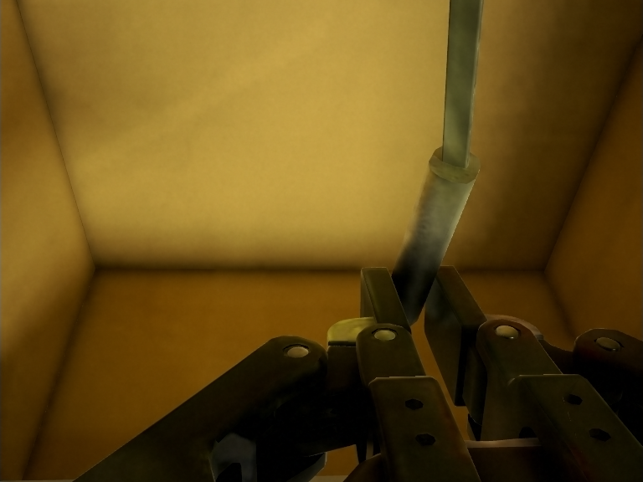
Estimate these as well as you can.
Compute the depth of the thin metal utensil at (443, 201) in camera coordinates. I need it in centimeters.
13.5 centimeters.

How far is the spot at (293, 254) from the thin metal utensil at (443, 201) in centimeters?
32.4 centimeters.

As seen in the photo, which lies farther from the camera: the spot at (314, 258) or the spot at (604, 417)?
The spot at (314, 258).

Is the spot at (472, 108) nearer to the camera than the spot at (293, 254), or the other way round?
The spot at (472, 108).

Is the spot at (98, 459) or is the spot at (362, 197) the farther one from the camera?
The spot at (362, 197).

